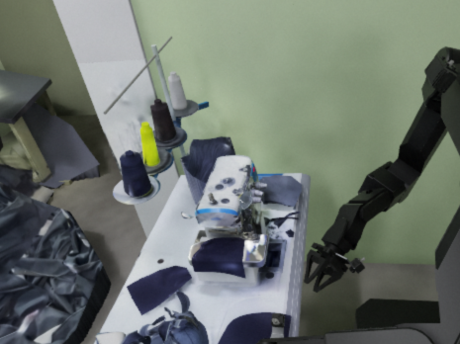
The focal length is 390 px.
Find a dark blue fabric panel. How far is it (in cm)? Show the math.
Pixel: (156, 285)
Endpoints: (133, 301), (188, 270)
Apparent span = sqrt((188 - 133)**2 + (301 - 270)**2) = 63 px
True span ~ 17.7 cm
Distance = focal length * true span / apparent span = 390 * 17.7 / 63 = 109.6 cm
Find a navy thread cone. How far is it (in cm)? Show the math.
Pixel: (138, 181)
Endpoints: (125, 152), (140, 195)
Apparent span = sqrt((140 - 125)**2 + (195 - 152)**2) = 46 px
True span ~ 12.7 cm
Distance = focal length * true span / apparent span = 390 * 12.7 / 46 = 107.7 cm
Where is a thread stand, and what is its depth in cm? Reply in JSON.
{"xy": [164, 162], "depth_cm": 120.5}
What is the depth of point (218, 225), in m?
1.066
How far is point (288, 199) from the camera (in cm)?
141.7
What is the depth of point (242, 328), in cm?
101.0
